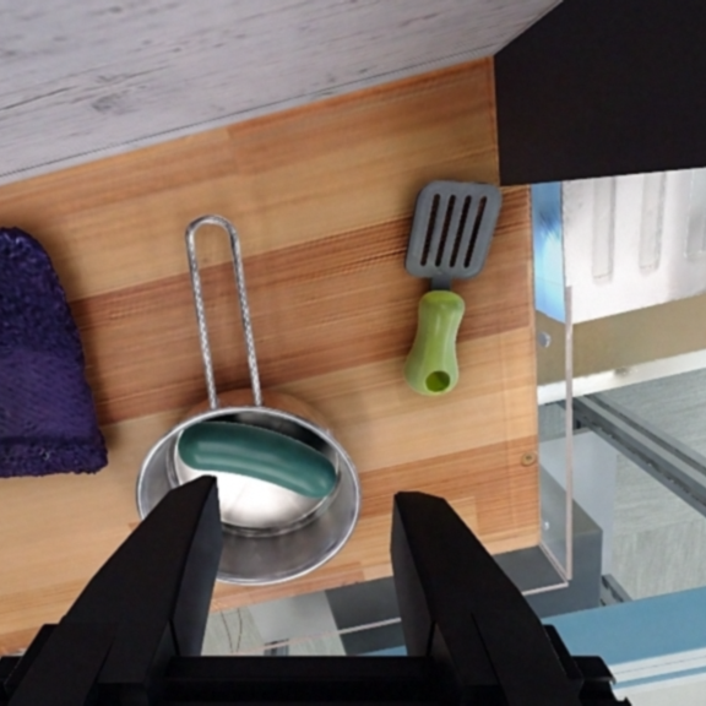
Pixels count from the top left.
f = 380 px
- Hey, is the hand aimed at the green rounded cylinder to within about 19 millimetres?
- no
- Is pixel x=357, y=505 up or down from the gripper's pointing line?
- down
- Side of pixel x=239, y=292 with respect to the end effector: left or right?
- left
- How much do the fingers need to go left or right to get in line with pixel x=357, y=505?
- 22 millimetres right
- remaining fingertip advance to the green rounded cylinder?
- 59 millimetres
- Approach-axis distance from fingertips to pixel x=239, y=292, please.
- 56 millimetres
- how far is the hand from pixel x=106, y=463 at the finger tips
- 123 millimetres
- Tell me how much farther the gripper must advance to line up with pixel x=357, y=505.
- 56 millimetres
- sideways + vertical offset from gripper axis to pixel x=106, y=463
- 95 millimetres left / 36 millimetres down
